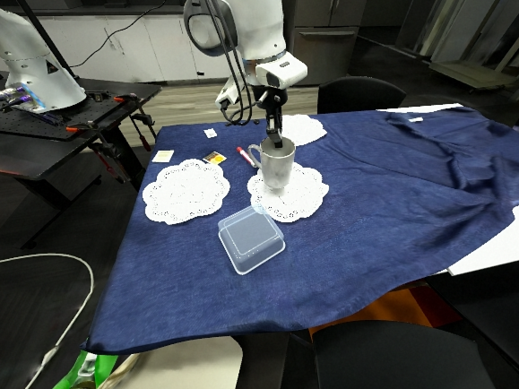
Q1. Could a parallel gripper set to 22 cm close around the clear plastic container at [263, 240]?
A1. yes

